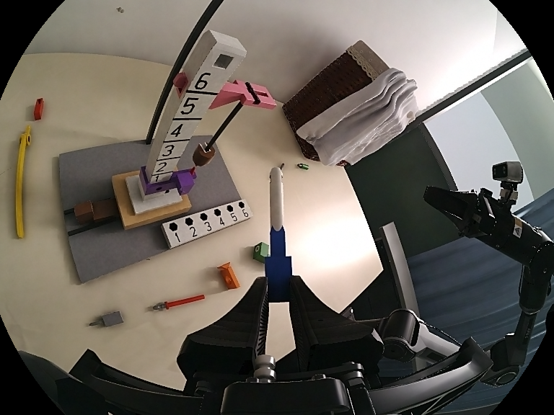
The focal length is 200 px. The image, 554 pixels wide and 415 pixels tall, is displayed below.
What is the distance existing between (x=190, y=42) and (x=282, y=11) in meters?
0.37

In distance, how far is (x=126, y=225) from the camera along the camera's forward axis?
0.656 ft

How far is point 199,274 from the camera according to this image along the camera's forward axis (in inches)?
10.94

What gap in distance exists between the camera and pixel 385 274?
91.4cm

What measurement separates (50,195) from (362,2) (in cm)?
78.5

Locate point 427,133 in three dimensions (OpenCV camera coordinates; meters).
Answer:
(0.949, -0.467, 0.989)

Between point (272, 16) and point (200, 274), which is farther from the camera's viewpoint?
point (272, 16)

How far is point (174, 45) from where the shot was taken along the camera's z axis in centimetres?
34.1

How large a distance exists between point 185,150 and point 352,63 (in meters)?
0.49

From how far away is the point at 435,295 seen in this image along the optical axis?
90.5 cm

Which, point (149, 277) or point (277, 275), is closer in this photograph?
point (277, 275)

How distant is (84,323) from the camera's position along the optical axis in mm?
139

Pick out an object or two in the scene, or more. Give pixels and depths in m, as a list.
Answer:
- dark rod (226, 122): 0.186 m
- bracket (229, 90): 0.138 m
- wedge (86, 215): 0.168 m
- blue block (283, 271): 0.116 m
- red rod (183, 301): 0.238 m

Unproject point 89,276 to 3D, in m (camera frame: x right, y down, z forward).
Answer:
(-0.227, 0.083, 0.163)

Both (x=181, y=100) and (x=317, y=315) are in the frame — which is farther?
(x=181, y=100)

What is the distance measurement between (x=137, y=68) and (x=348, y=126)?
21.75 inches

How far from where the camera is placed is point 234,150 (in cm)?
42.9

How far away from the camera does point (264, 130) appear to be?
1.760 feet
